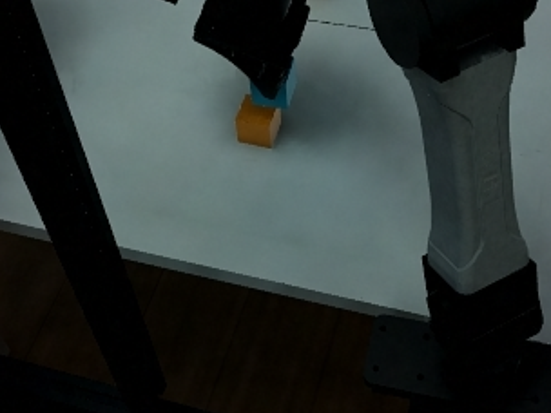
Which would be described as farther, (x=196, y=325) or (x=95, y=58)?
(x=196, y=325)

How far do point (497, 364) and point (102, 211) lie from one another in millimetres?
348

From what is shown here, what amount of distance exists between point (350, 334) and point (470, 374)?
974 millimetres

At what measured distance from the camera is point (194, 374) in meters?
1.72

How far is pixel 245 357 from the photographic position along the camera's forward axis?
173.4cm

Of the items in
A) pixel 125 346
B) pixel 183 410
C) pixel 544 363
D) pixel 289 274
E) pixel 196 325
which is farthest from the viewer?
pixel 196 325

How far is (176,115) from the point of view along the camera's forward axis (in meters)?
1.09

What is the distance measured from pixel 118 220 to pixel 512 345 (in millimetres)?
451

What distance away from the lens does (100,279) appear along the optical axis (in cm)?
68.3

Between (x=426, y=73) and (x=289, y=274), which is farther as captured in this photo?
(x=289, y=274)

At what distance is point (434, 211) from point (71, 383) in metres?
0.41

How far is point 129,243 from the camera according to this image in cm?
99.4

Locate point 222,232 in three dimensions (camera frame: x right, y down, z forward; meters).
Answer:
(-0.057, 0.028, 0.995)

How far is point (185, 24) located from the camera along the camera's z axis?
1.18 meters

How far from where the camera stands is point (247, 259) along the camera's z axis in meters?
0.97

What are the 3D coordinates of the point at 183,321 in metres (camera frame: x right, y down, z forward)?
(-0.173, 0.218, 1.784)

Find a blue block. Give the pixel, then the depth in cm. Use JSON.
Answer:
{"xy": [290, 82], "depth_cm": 99.0}

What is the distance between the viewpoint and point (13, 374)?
0.93m
